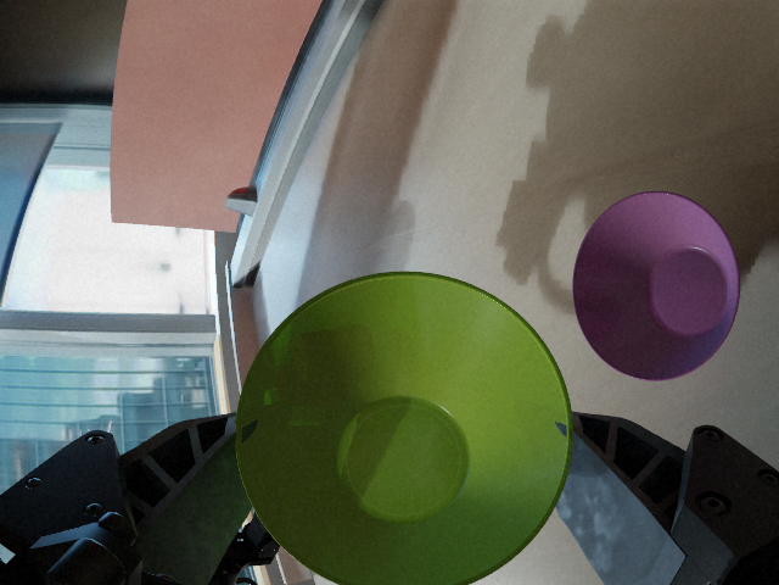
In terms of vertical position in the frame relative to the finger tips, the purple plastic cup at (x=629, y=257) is further up.
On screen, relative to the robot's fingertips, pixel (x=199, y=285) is higher.
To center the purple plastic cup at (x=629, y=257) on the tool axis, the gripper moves 4.8 inches to the right and 1.7 inches up.
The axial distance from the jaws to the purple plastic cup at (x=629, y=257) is 2.9 inches.
